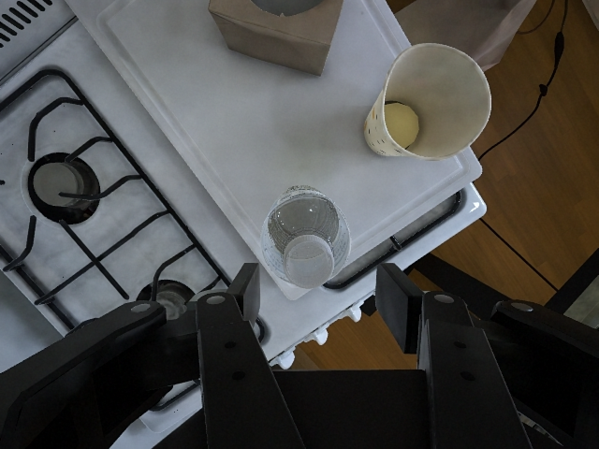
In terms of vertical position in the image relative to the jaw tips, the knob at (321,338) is further down.
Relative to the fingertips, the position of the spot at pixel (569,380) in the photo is lower.
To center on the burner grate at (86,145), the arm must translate left.
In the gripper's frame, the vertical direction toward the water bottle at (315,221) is up.
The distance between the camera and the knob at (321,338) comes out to 46.1cm.
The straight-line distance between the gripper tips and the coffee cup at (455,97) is 22.8cm.
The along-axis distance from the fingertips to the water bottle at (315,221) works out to 4.1cm.
